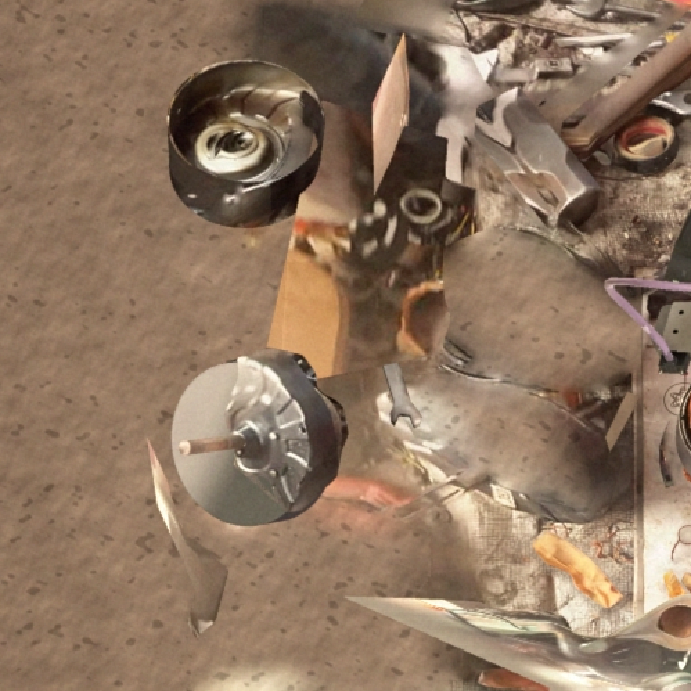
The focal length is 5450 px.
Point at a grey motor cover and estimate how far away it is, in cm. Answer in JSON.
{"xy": [279, 427], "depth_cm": 451.1}
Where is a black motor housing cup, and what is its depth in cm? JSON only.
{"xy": [262, 147], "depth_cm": 478.9}
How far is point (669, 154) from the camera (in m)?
4.838
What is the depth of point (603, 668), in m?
4.308
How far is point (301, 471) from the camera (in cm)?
450.9
